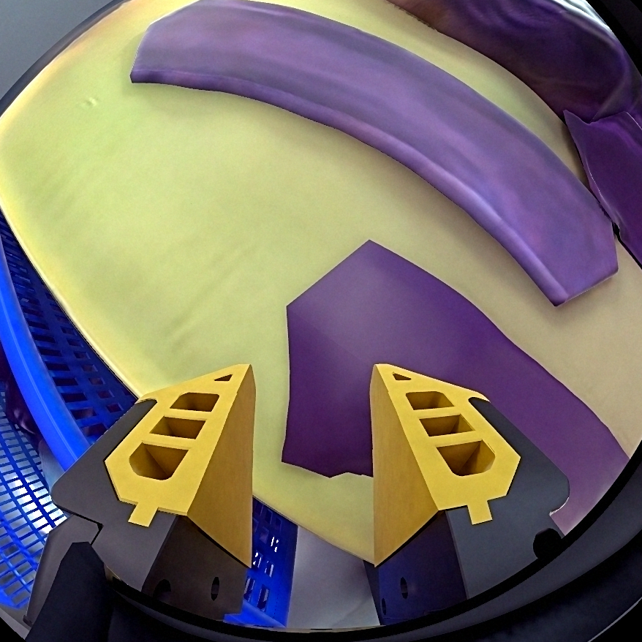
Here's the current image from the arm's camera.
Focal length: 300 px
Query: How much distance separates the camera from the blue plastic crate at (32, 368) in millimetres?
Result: 147mm.
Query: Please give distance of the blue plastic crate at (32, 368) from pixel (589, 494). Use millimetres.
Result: 436mm.
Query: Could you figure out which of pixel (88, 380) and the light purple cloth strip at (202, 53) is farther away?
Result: Pixel (88, 380).
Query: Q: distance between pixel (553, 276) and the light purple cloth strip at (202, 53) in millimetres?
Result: 304mm.
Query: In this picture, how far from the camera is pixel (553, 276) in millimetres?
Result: 153mm.
